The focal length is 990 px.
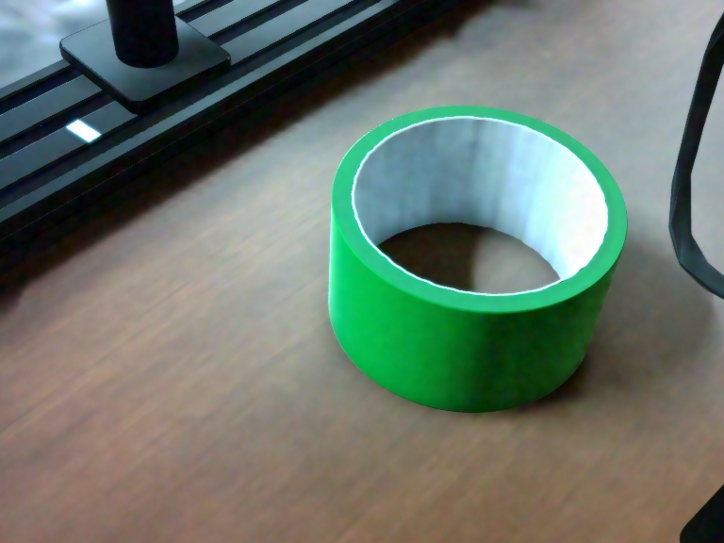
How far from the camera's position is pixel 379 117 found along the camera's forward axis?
0.40 meters

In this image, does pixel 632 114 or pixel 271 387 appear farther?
pixel 632 114

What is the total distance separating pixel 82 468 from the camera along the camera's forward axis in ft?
0.94

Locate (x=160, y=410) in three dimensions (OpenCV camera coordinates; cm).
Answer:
(-6.1, 4.2, 30.1)

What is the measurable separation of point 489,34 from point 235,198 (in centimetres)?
15.3

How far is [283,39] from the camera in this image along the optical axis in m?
0.40

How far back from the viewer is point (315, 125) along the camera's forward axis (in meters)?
0.39

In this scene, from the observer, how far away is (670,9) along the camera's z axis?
0.46m

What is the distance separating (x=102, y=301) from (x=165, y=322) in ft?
0.08

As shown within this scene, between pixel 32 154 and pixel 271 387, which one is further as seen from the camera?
pixel 32 154

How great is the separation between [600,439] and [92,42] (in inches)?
9.30

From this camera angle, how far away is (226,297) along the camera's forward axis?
332 mm

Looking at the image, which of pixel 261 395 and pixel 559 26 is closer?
pixel 261 395

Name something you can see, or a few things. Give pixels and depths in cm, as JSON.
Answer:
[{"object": "green tape roll", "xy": [421, 341], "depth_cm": 28.4}]

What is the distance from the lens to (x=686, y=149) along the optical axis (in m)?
0.22

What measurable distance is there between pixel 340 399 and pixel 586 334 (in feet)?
0.26

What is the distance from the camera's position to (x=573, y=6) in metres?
0.46

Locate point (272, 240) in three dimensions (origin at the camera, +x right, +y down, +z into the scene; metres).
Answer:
(-0.031, -0.011, 0.351)
